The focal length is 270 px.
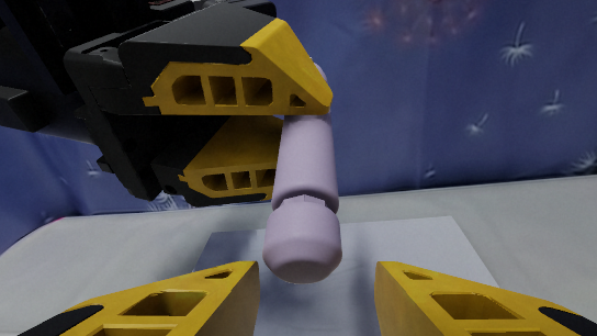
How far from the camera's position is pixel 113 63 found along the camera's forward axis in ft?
0.278

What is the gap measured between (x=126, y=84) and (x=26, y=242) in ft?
1.511

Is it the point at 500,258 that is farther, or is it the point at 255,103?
the point at 500,258

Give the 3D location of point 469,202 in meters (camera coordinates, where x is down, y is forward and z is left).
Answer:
(0.041, 0.312, -0.207)

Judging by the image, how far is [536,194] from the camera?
302 mm

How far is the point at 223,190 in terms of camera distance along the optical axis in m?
0.127

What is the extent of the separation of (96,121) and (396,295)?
11.6 centimetres

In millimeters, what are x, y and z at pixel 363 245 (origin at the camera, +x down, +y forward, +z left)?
(82, 285, -71)

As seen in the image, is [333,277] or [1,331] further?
[1,331]

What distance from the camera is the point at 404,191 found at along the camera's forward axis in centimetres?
35.4

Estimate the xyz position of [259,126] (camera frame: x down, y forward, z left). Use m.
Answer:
(-0.022, 0.138, 0.020)

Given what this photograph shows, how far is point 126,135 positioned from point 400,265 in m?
0.111

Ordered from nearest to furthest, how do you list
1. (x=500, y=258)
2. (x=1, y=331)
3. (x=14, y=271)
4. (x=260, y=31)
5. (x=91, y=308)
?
(x=91, y=308) → (x=260, y=31) → (x=500, y=258) → (x=1, y=331) → (x=14, y=271)

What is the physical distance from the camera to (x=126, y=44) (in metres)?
0.081

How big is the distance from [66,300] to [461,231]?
1.393 feet

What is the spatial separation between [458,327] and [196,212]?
40.4cm

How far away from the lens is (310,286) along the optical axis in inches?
10.06

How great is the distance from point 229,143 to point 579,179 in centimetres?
42.2

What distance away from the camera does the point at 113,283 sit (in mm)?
311

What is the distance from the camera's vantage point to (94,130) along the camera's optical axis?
10.7cm

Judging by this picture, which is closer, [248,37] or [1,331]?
[248,37]

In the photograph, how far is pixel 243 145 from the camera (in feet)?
0.417

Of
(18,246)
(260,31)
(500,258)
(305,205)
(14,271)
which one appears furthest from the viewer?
(18,246)
